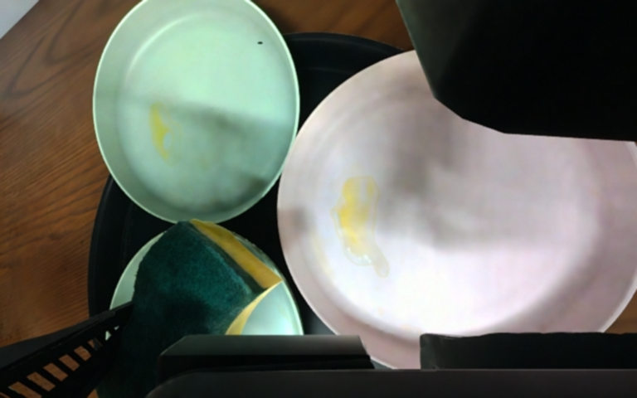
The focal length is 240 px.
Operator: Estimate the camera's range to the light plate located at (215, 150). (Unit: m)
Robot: 0.211 m
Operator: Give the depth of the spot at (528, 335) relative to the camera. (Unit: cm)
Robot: 4.3 cm
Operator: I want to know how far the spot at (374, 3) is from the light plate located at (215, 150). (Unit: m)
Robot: 0.179 m
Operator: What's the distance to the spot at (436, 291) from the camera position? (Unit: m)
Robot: 0.149 m
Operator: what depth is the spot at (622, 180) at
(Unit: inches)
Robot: 4.2 in
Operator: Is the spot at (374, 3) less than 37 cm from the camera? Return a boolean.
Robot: true
